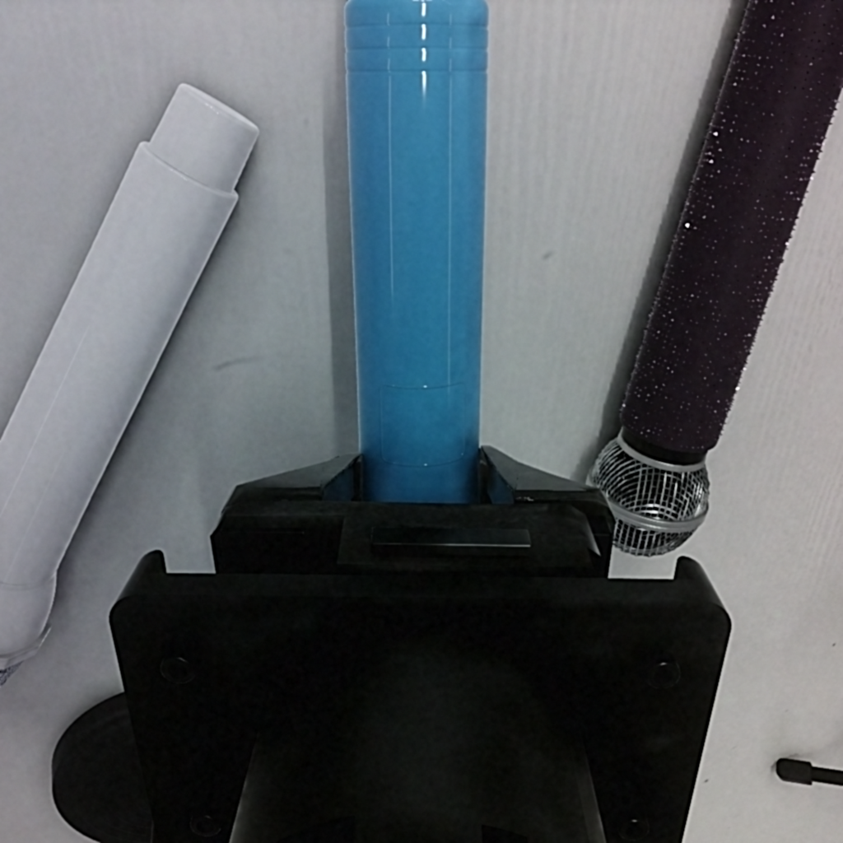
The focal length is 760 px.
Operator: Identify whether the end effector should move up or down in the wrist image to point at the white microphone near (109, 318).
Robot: up
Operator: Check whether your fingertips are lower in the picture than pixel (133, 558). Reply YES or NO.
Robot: NO
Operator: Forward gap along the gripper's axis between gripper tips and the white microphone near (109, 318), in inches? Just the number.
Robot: 0.8
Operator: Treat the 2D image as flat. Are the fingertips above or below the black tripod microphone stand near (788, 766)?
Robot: above
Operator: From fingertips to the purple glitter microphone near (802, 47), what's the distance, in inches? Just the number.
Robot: 6.9
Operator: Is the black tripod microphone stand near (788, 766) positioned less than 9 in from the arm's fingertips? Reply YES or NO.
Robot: NO
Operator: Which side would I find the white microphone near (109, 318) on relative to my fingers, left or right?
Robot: left
